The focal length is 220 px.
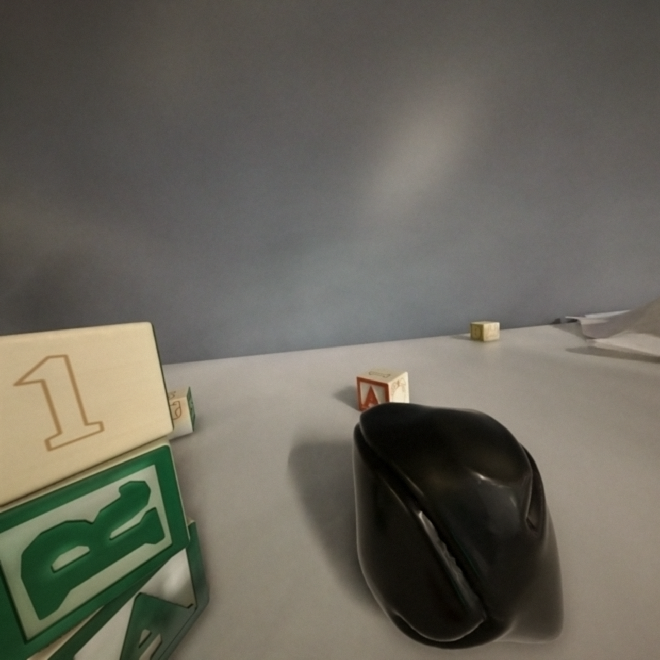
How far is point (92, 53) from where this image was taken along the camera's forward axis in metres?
0.37

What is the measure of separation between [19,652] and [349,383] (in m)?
0.22

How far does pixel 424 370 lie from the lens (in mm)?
260

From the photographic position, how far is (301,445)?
143 mm

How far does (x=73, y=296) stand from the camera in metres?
0.41

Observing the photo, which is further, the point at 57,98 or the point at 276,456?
the point at 57,98

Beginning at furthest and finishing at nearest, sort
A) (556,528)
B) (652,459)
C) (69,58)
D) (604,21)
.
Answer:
(604,21) → (69,58) → (652,459) → (556,528)

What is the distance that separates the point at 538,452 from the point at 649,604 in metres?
0.06

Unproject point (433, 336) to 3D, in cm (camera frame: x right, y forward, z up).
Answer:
(22.0, 45.5, -1.5)

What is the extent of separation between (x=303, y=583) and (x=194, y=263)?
0.48 meters

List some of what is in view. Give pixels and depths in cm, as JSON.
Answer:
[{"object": "cream cube", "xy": [483, 328], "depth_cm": 36.9}, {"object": "white cloth", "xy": [641, 323], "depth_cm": 27.6}]

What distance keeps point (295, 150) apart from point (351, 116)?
0.395ft

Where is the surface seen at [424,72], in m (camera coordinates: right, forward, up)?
(0.173, 0.394, 0.471)

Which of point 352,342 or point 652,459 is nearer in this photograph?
point 652,459

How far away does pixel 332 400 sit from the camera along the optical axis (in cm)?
20.5

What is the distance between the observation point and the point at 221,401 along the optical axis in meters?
0.23

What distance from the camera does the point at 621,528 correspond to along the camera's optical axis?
0.260 feet

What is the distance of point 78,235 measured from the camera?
1.312 ft
